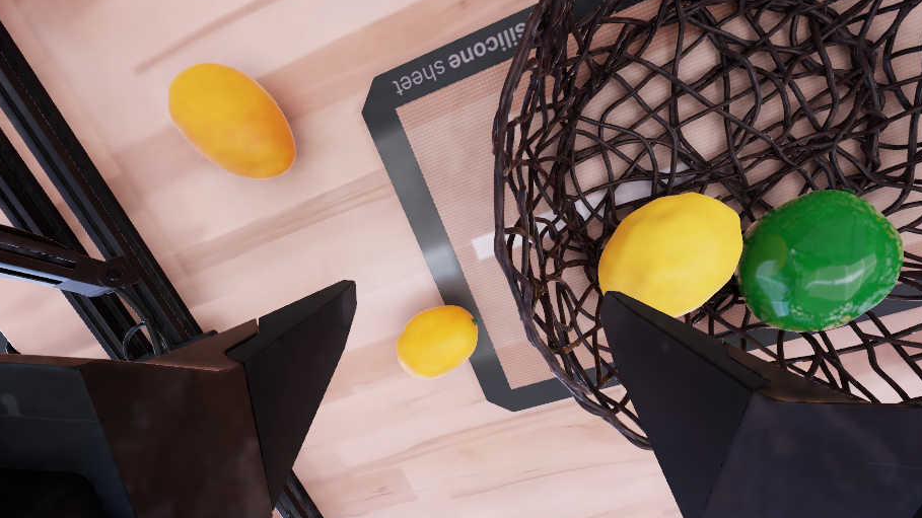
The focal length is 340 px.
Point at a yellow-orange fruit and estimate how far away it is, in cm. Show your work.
Location: (229, 138)
Edges: (201, 153), (265, 90)
Size in pixels = √((265 - 201)² + (153 - 90)²) = 90 px
Actual size ≈ 5.6 cm
Depth = focal length · actual size / size in pixels = 340 · 5.6 / 90 = 21.2 cm
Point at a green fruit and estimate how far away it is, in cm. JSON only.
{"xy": [826, 249], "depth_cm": 18.2}
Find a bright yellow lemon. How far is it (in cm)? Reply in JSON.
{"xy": [692, 260], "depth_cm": 18.6}
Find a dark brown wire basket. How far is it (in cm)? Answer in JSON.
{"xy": [553, 11], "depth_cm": 12.7}
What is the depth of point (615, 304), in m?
0.099
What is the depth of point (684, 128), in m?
0.235
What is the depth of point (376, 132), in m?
0.250
